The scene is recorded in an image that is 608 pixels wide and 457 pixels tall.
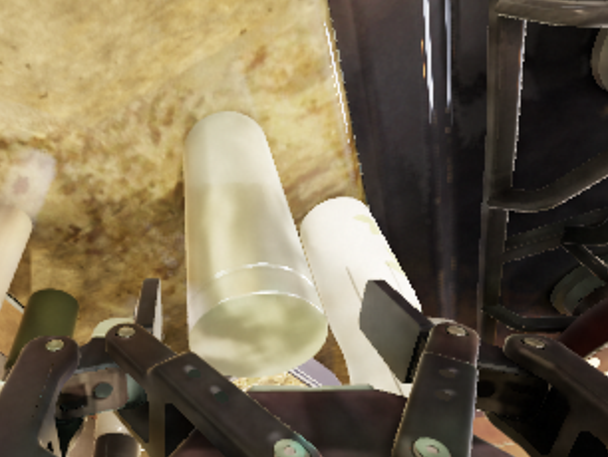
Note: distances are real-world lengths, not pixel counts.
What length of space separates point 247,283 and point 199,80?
14.9 centimetres

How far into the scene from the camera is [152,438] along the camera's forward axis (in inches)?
3.64

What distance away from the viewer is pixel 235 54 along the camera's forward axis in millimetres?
242

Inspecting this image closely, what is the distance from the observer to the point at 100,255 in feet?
0.975

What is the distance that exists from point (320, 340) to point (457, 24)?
0.663 ft

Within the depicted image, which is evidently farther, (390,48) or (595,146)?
(595,146)

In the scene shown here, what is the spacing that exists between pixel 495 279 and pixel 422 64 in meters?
0.175

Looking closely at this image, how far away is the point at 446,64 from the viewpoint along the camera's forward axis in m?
0.286

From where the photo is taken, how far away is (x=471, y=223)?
380 millimetres

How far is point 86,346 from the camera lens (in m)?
0.103

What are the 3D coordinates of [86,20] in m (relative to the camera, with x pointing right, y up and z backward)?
(-0.117, 0.108, -0.208)

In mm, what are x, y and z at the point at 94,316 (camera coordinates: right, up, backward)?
(-193, -79, -335)

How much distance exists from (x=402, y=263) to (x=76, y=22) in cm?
28.3

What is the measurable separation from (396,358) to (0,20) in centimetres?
24.4

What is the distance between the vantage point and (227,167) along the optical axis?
0.207 meters

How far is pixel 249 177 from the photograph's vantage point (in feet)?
0.662

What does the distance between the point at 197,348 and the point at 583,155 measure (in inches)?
12.53

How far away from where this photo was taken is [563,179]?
0.945 ft

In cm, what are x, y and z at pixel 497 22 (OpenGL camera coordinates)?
(8.0, 9.3, -24.0)
